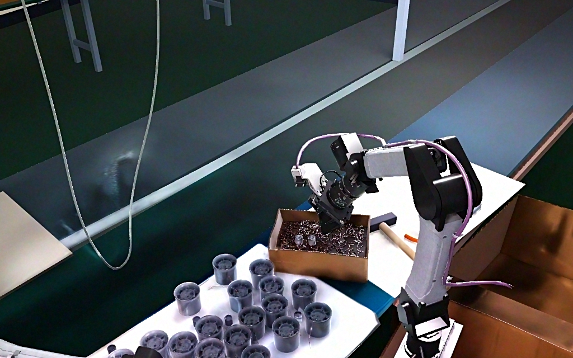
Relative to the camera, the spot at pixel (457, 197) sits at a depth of 86.9cm.
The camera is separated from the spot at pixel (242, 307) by 120.5cm.
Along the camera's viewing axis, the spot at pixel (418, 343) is 104.9cm out.
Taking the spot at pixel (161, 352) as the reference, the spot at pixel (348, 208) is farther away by 17.9cm.
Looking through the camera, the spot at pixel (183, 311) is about 120.0cm away.
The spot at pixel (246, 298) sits 119.3cm from the camera.
